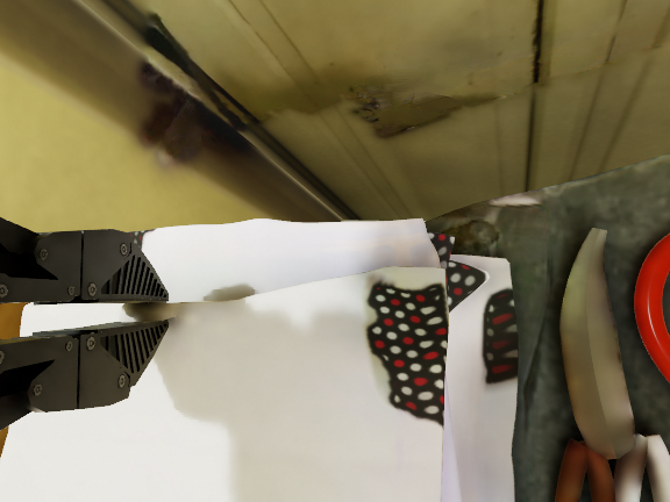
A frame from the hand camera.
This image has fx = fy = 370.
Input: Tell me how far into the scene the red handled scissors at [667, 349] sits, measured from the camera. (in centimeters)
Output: 18.0cm
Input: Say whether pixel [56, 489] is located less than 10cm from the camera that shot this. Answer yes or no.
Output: No
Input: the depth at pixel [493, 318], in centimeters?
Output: 21.1cm
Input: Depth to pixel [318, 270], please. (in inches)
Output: 8.4in
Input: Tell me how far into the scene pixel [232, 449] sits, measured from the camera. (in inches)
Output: 7.1in
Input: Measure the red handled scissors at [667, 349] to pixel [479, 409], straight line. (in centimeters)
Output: 8.3cm
